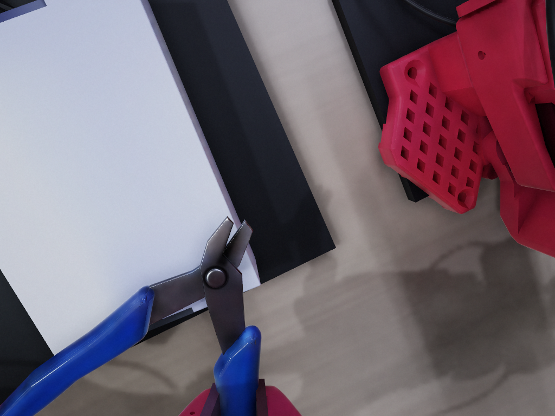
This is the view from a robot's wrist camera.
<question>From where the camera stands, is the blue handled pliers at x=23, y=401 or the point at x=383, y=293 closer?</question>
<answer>blue handled pliers at x=23, y=401</answer>
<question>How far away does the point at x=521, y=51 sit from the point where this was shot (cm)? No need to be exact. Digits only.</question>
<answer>12</answer>
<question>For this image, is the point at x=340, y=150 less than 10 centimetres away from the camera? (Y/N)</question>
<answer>N</answer>
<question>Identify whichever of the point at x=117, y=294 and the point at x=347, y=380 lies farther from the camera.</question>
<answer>point at x=347, y=380</answer>
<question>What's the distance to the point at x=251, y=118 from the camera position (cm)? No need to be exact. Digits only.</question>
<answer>17</answer>
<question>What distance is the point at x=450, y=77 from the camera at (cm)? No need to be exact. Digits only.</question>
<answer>16</answer>
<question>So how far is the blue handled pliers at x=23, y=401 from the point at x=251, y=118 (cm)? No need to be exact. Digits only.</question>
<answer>14</answer>
